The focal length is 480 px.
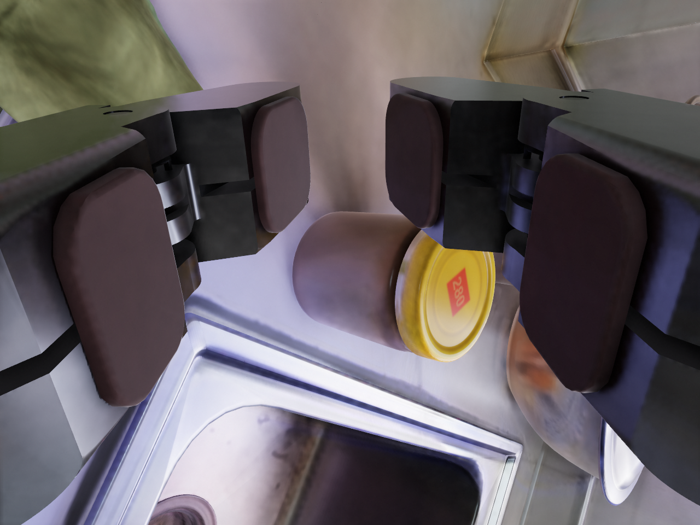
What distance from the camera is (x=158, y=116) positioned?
0.084 m

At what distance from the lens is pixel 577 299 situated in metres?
0.061

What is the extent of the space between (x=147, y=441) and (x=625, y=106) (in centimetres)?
21.1

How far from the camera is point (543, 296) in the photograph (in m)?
0.070

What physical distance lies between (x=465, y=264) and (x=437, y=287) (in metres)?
0.023

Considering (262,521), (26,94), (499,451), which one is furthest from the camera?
(262,521)

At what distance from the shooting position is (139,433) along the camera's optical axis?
0.204m

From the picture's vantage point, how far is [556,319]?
0.219ft

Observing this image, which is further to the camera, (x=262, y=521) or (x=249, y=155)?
(x=262, y=521)

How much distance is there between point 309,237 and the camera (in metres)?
0.252

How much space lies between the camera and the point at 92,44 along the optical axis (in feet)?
0.540

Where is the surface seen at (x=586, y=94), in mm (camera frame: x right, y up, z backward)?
(44, 31, -89)

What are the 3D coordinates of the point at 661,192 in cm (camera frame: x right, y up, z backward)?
(3.2, 0.7, -4.9)

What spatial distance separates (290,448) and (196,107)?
532mm

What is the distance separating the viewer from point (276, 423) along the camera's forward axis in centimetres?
54.6

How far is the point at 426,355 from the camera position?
0.213 meters

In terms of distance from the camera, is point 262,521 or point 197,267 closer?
point 197,267

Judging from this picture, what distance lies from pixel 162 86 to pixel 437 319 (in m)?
0.147

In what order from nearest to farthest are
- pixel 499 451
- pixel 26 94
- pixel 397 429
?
pixel 26 94
pixel 397 429
pixel 499 451

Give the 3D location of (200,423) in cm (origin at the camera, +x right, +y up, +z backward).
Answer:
(-7.3, -7.8, -23.3)

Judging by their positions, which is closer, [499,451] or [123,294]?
[123,294]

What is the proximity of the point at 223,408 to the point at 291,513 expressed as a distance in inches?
15.54

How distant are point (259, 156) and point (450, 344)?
0.149 meters
